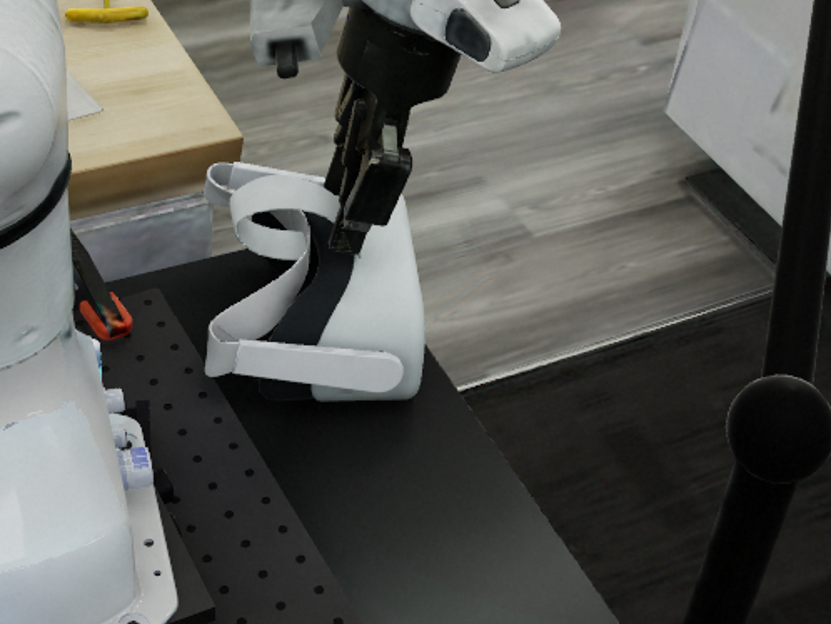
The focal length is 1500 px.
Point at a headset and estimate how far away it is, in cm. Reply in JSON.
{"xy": [332, 356], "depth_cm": 95.9}
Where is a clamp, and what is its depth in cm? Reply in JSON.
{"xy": [109, 311], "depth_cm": 103.4}
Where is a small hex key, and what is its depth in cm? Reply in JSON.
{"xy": [77, 15], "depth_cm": 132.2}
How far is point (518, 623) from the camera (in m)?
0.90
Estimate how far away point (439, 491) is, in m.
0.97
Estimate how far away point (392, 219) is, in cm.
105.1
